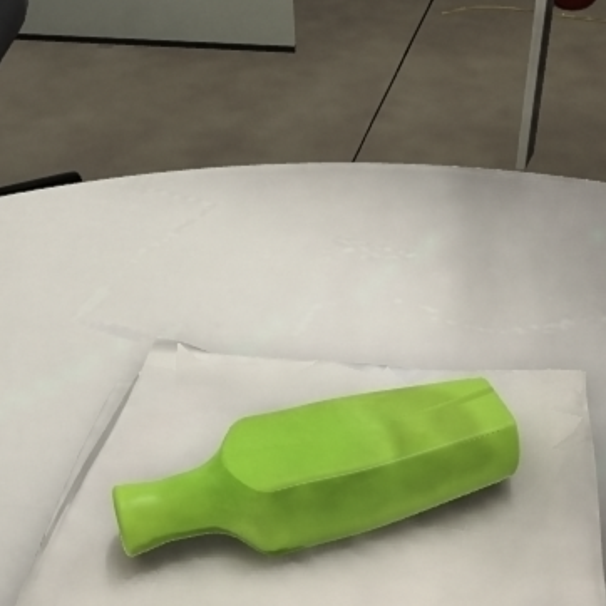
Camera distance of the spot at x=389, y=248?

43.3 cm

What's the camera depth reading for the spot at x=71, y=325?

40.1 cm

From the camera's point of view, is the spot at x=377, y=278 more than 20 cm away?

Yes

Say the depth of the spot at x=536, y=84.

46.4 cm

Distance of the spot at x=261, y=479 from the lens?

27.1 cm

Depth reading at the spot at x=541, y=553?

27.5 cm

